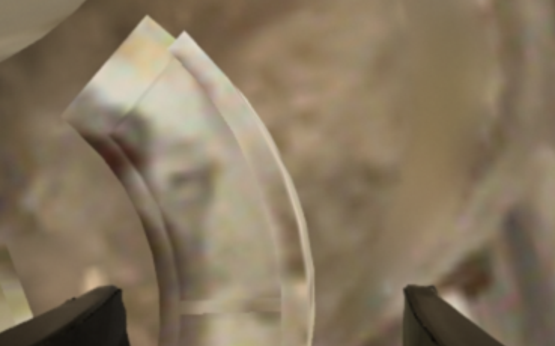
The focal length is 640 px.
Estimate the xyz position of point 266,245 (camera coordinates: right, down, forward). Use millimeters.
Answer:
(-2, 12, 106)

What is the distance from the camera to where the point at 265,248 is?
0.349 feet

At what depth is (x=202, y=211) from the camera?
10.8cm

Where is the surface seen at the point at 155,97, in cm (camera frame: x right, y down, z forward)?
(-2.0, -1.3, 11.0)

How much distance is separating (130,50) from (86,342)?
0.155ft

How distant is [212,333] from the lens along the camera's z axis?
107 mm

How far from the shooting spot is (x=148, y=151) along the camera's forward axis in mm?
109

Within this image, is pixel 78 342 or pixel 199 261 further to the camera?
pixel 199 261

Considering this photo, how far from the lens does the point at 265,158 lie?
10.3cm

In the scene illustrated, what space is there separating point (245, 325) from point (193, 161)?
2.9cm

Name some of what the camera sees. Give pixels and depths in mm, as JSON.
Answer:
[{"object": "beige half ring", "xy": [148, 103], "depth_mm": 110}]

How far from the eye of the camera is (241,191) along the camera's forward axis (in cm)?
10.7

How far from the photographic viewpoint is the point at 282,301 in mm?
102

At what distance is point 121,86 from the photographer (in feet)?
0.356

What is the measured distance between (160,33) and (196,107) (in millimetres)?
13
